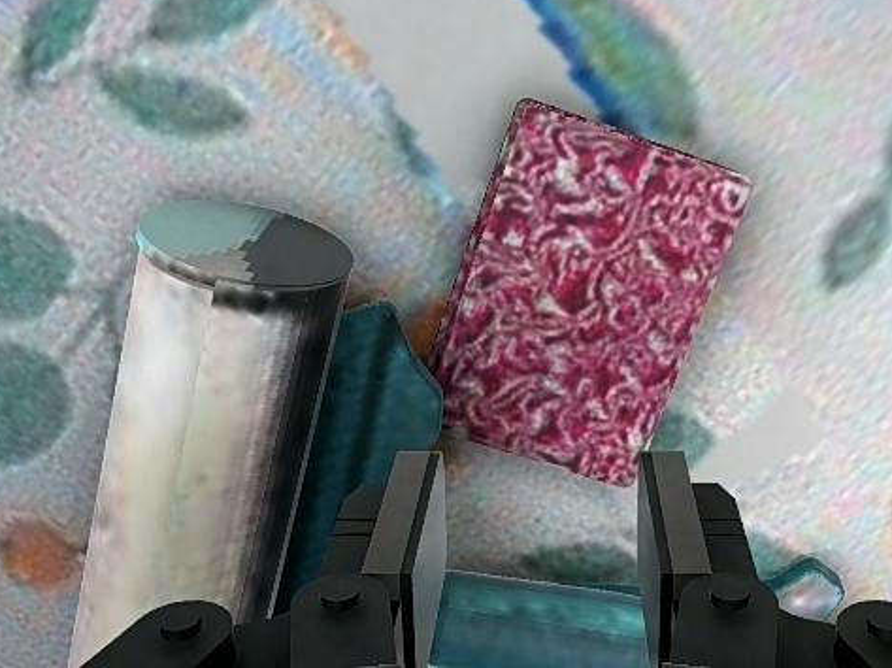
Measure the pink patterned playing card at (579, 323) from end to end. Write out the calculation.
Actual size ~ 8.6 cm
Edges: (534, 460), (640, 141)
Size in the image = sqrt((640 - 534)**2 + (460 - 141)**2) = 336 px
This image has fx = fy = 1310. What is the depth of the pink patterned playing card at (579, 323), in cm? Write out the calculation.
Distance from the camera = focal length * actual size / size in the image = 1310 * 8.6 / 336 = 33.5 cm
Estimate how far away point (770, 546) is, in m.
0.35
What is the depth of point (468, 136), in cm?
31.4
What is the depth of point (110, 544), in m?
0.30
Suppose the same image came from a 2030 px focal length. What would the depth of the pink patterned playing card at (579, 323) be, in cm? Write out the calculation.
Distance from the camera = focal length * actual size / size in the image = 2030 * 8.6 / 336 = 52.0 cm
